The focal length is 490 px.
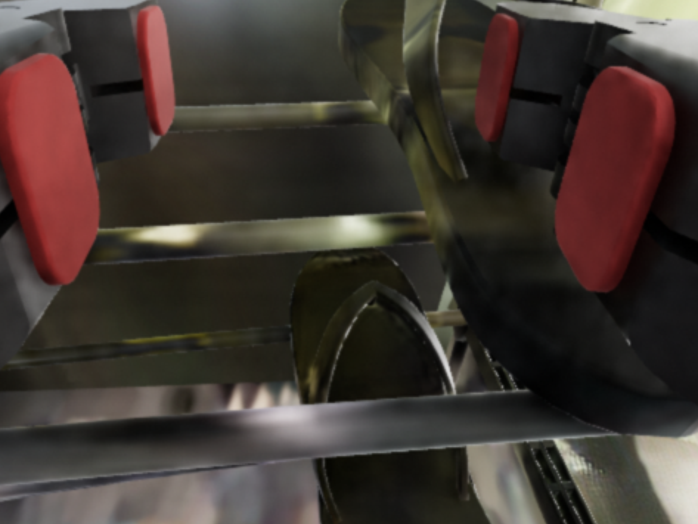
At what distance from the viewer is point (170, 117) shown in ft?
0.475

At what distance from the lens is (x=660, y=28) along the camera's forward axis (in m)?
0.094

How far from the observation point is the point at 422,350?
0.324 metres

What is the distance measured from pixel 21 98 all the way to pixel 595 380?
0.392 feet

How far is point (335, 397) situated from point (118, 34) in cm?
23.0

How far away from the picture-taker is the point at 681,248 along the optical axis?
6.8cm

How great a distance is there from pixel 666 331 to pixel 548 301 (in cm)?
5.5

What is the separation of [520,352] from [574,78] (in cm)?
6.9

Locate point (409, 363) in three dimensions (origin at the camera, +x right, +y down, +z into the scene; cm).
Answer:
(3.6, 5.9, 31.5)

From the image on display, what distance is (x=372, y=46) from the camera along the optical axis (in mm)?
241

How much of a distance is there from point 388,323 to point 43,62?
0.945 ft

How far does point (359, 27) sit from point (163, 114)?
0.535 feet

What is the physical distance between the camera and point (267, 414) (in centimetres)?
11.9

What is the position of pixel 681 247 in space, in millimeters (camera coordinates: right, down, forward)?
(44, -3, 68)

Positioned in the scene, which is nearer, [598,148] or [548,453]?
[598,148]

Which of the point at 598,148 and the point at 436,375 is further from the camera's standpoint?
the point at 436,375

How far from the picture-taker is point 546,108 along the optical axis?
12.5 cm

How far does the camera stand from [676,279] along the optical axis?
0.221 ft

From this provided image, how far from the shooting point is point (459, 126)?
0.188 meters

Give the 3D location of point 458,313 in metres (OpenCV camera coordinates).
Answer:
(0.079, 0.033, 0.373)
